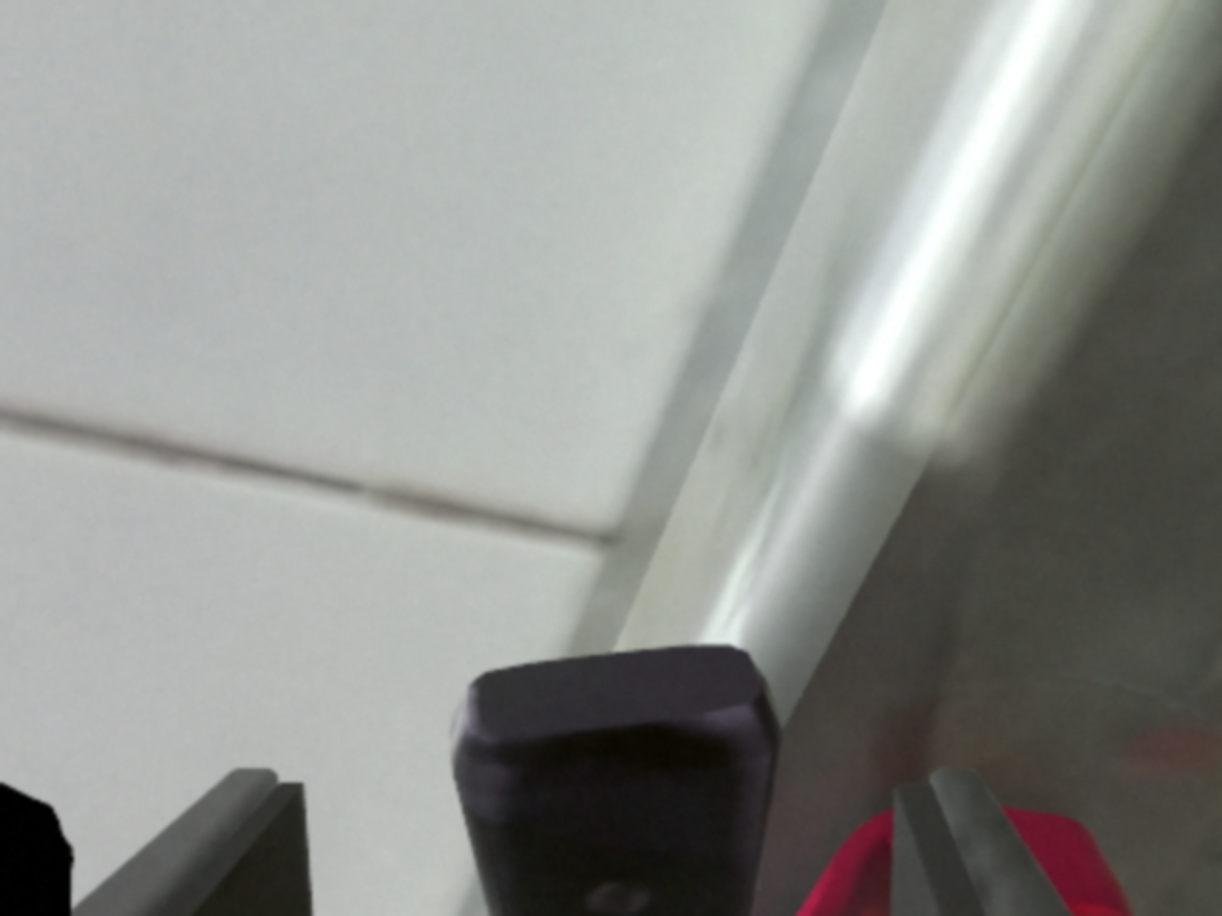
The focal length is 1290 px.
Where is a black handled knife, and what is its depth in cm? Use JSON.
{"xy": [585, 883], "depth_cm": 11.9}
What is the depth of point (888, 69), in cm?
14.5
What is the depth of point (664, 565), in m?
0.18
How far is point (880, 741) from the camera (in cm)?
16.3
